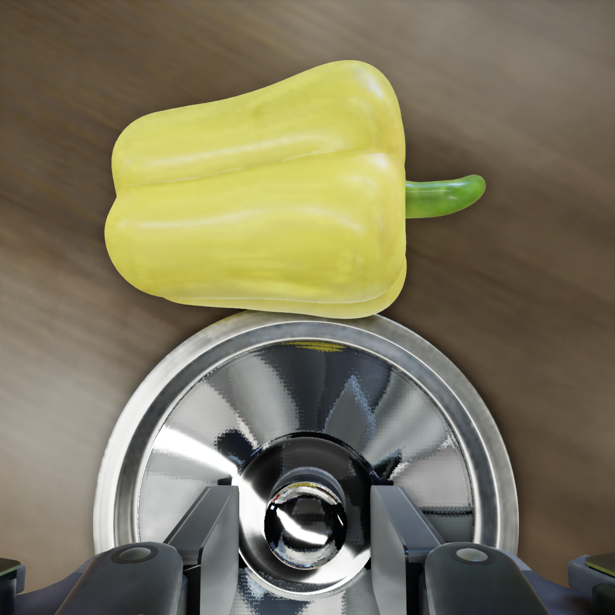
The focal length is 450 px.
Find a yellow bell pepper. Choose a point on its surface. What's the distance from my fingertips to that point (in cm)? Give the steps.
Where the fingertips would meet: pixel (305, 534), depth: about 10.2 cm
Yellow bell pepper: pixel (295, 182), depth: about 7.1 cm
Forward = object depth - fingertip depth = 7.1 - 10.2 = -3.1 cm
Right of the fingertips: about -0.1 cm
Down from the fingertips: about -7.1 cm
Distance = sqrt(forward^2 + right^2 + down^2) = sqrt((-3.1)^2 + (-0.1)^2 + (-7.1)^2) = 7.7 cm
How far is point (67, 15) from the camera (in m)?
0.122
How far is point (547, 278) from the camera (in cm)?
11.4
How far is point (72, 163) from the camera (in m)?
0.117
